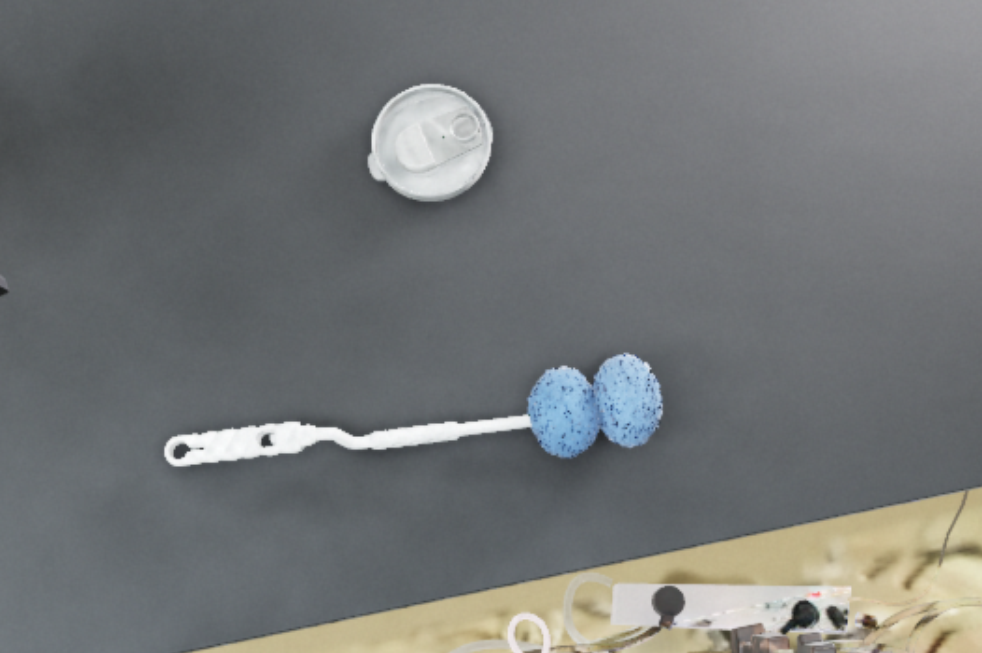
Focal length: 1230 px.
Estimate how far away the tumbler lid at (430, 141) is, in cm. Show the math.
Actual size ≈ 8.9 cm
Edges: (378, 116), (485, 169)
Apparent size = √((485 - 378)² + (169 - 116)²) = 119 px
Depth = focal length × actual size / apparent size = 1230 × 8.9 / 119 = 92.0 cm
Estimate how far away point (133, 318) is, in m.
0.872
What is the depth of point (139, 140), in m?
0.903
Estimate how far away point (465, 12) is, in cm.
94.1
